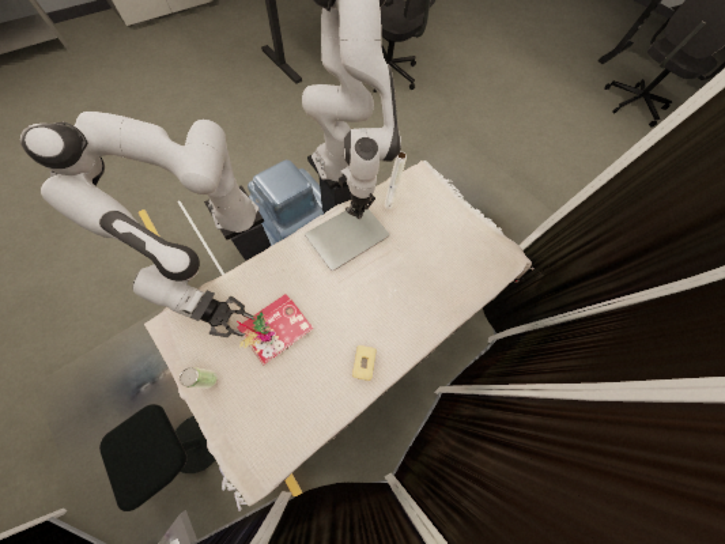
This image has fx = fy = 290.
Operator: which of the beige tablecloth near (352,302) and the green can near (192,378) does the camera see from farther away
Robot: the beige tablecloth
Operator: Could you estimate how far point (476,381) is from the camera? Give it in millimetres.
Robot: 1309 millimetres
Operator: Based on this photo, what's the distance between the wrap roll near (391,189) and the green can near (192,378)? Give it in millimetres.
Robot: 952 millimetres
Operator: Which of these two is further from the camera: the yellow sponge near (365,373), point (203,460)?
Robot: point (203,460)
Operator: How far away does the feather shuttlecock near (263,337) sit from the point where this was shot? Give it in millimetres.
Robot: 950 millimetres
